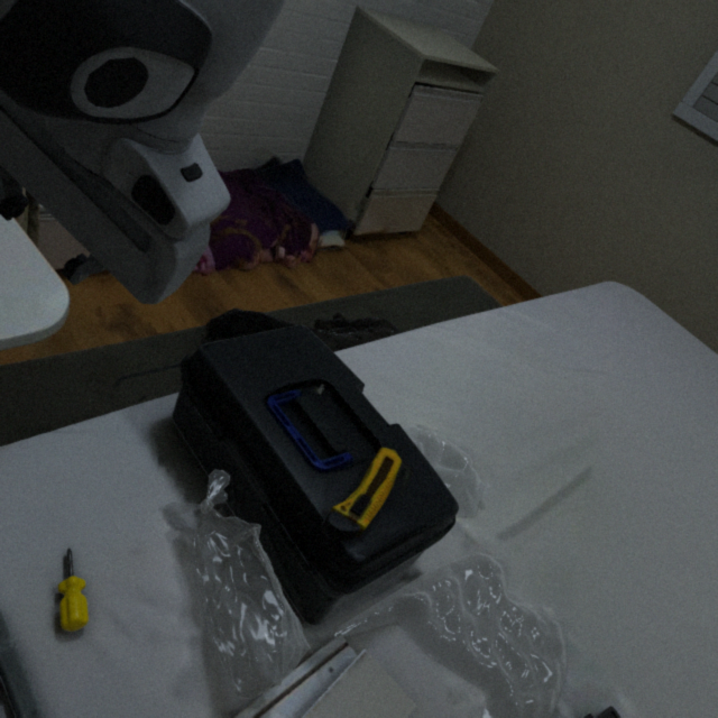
the yellow utility knife at (364, 500) depth from viewpoint: 25.9 inches.
the crumpled clear plastic wrap at (467, 641) depth from viewpoint: 29.2 inches.
foreground pick, point (294, 247) vs the short yellow handled screwdriver at (79, 608): The short yellow handled screwdriver at (79, 608).
farther item, point (132, 143) vs the large clear plastic bag at (249, 635): The large clear plastic bag at (249, 635).
nearest pick (point (230, 445), point (62, 58)): Point (62, 58).
